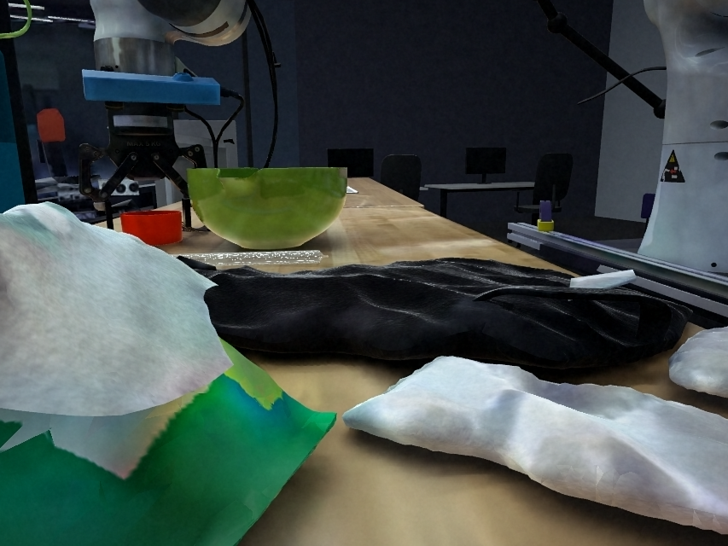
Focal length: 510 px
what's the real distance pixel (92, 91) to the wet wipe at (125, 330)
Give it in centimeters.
50.2
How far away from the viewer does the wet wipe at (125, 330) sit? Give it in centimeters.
9.5
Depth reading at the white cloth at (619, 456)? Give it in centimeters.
13.3
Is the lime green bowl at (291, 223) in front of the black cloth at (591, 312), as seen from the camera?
no
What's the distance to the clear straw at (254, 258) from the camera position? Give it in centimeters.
48.3
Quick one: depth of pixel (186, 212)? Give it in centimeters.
64.5
